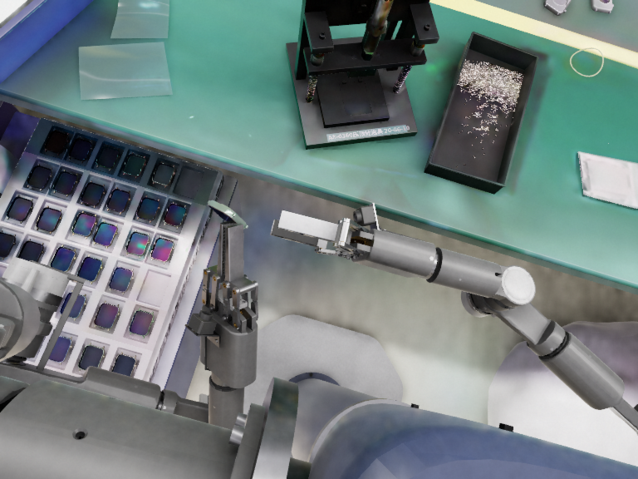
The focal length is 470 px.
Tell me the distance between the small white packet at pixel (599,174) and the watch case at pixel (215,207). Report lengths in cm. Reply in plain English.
Straight-line distance, the small white packet at pixel (599,174) to the watch case at pixel (215,207): 60.3cm.
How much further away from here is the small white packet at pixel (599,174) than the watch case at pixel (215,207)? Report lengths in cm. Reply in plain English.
The difference in camera distance, the small white packet at pixel (599,174) minus the watch case at pixel (215,207), is 19.2cm.
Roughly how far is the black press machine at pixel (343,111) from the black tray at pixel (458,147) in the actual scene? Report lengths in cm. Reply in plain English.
Measured in 3D, the distance from the black press machine at pixel (343,111) to the black tray at pixel (458,147) is 19.1cm.
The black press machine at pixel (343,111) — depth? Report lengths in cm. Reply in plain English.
Measured from the camera, the black press machine at pixel (343,111) is 68.7cm away.
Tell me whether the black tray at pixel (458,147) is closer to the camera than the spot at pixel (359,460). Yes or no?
No
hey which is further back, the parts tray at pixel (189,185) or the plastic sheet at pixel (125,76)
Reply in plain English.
Out of the parts tray at pixel (189,185) and the plastic sheet at pixel (125,76), the one further from the camera is the parts tray.
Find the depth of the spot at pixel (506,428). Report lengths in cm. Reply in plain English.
The distance from the camera to the spot at pixel (506,428) is 24.4cm.
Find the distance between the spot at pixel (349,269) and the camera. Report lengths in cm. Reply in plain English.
The picture puts the spot at pixel (349,269) at a depth of 144.3cm.
